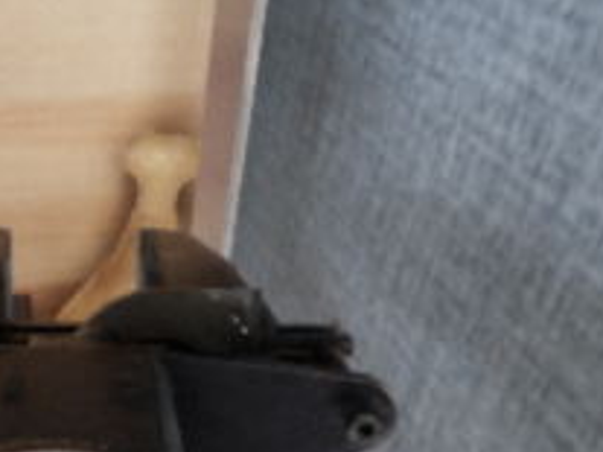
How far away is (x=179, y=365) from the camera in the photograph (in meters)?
0.126

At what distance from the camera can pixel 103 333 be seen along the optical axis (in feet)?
0.418

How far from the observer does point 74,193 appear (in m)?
0.227

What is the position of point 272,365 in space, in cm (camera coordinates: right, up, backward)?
(-0.5, -2.1, -13.1)

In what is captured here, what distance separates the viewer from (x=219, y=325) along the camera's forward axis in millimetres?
136

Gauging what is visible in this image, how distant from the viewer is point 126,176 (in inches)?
9.09

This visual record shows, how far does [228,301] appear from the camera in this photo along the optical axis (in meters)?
0.141

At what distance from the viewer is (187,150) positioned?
22.1 cm

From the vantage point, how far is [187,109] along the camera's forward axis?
0.228 metres

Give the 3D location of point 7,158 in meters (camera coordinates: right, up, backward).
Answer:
(-0.078, 0.018, -0.213)

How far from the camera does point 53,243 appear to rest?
0.763 feet
